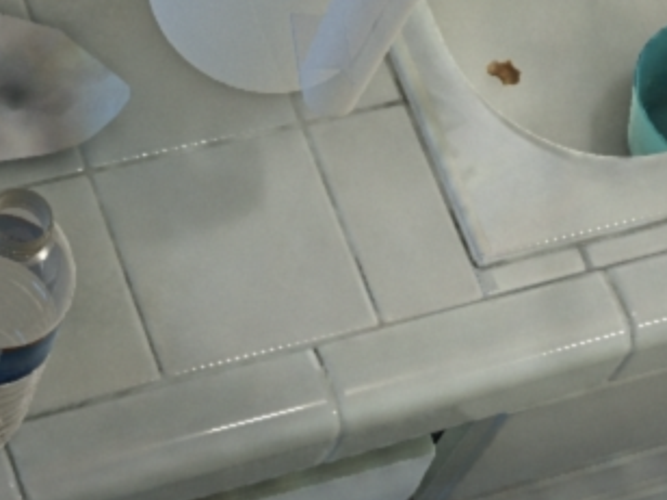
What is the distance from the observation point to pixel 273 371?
4.811ft

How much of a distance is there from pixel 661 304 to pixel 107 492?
0.297 metres

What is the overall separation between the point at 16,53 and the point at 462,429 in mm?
306

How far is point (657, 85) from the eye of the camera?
5.961 ft

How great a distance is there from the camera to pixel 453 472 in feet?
5.376

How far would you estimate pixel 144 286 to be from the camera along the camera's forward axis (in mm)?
1471

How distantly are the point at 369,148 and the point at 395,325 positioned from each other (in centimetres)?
9.6

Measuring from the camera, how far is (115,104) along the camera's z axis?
4.765 feet

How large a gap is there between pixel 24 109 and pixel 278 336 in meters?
0.163

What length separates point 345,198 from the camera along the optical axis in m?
1.518

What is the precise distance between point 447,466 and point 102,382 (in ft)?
0.835

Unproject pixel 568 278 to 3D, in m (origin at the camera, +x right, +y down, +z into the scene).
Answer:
(0.116, 0.014, 1.528)

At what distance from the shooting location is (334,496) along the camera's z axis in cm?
155.7

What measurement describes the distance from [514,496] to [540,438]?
0.319 ft

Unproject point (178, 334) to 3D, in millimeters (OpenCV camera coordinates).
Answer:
(-73, 40, 1464)

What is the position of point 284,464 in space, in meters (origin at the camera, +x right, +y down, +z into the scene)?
(-0.023, 0.102, 1.481)

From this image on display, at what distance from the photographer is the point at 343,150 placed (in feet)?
5.016

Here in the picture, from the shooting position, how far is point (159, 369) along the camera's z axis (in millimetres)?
1455
